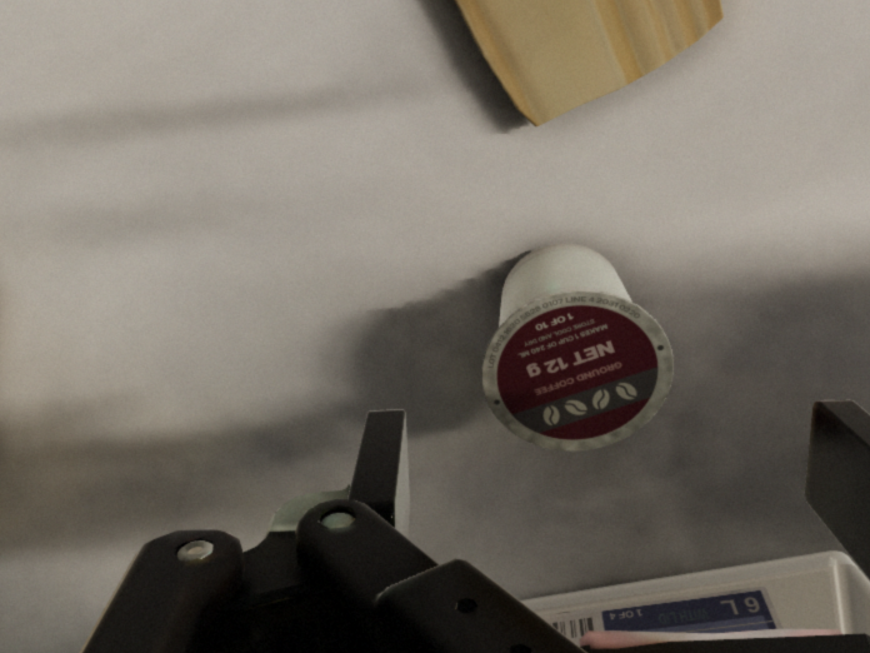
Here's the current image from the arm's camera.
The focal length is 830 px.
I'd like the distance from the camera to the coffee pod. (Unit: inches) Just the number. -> 8.3
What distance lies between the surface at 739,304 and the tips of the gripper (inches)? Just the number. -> 4.3
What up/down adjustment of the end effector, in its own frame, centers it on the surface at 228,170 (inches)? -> up by 1.6
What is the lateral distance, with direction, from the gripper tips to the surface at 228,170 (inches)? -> left by 3.7
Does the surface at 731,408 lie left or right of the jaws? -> right
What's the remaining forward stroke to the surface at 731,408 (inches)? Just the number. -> 3.9
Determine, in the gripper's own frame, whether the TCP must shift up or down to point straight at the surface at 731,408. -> down
